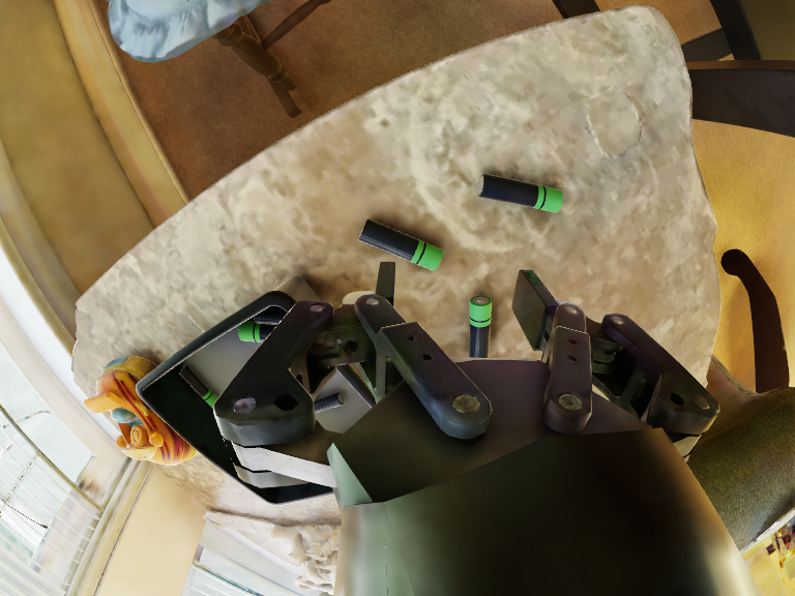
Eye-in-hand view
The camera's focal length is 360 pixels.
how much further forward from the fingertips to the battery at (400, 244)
In the gripper's forward direction, the gap from the tips to the battery at (400, 244) measures 1.6 in.
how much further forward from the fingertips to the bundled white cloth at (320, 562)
In the gripper's forward direction, the gap from the tips to the bundled white cloth at (320, 562) measures 0.3 in.
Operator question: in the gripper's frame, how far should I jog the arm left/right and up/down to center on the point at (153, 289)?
The in-plane displacement from the gripper axis to the point at (153, 289) amounts to 8.7 in left and 1.4 in down.
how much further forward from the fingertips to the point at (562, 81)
In the gripper's forward direction, the gap from the tips to the point at (562, 81) measures 2.1 in.
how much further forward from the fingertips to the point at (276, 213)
In the gripper's forward direction, the gap from the tips to the point at (276, 213) measures 2.3 in.
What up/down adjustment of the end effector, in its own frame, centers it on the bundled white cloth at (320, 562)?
The gripper's vertical error to the bundled white cloth at (320, 562), expressed in its own frame, is 15.0 in down.
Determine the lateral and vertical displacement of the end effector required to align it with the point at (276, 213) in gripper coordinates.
The in-plane displacement from the gripper axis to the point at (276, 213) amounts to 4.1 in left and 0.8 in up.
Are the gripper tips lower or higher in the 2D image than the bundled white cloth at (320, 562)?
The gripper tips are higher in the 2D image.
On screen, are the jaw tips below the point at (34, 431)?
No.
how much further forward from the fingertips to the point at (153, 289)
In the gripper's forward direction, the gap from the tips to the point at (153, 289) measures 2.4 in.
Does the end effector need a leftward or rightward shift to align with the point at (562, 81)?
To bring the tool in line with the point at (562, 81), nudge it right.
